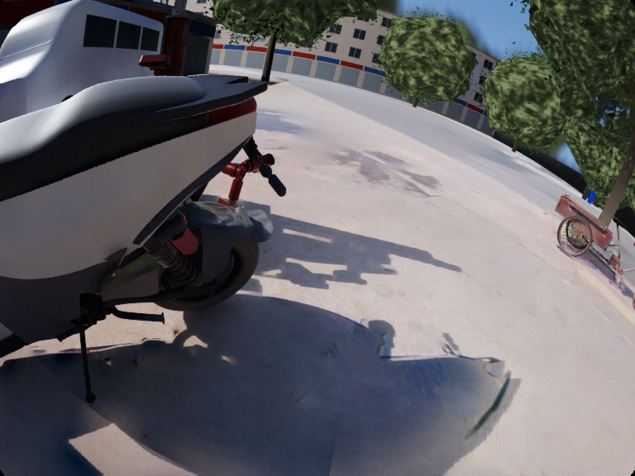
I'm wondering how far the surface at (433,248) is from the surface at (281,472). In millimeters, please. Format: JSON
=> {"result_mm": 1599}
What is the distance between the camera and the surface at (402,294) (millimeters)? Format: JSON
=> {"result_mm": 1225}
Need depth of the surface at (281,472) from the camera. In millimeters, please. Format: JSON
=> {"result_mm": 503}
